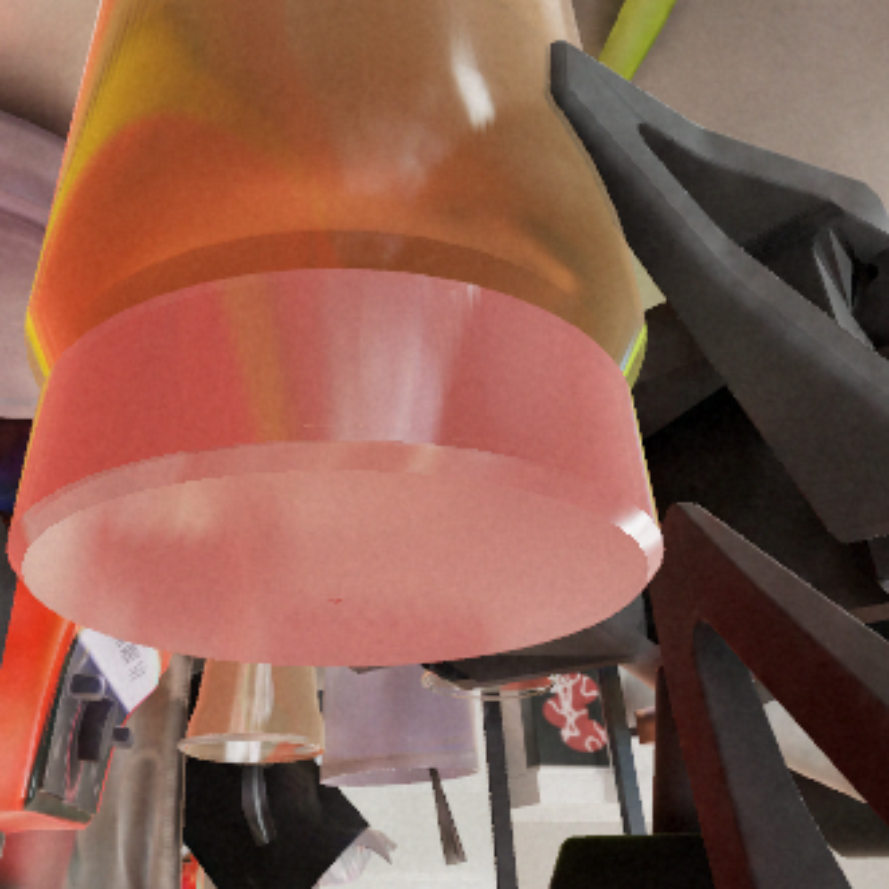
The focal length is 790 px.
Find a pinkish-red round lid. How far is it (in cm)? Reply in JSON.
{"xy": [525, 503], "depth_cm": 7.5}
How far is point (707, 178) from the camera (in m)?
0.121
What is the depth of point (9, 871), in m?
0.446
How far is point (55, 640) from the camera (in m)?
0.316
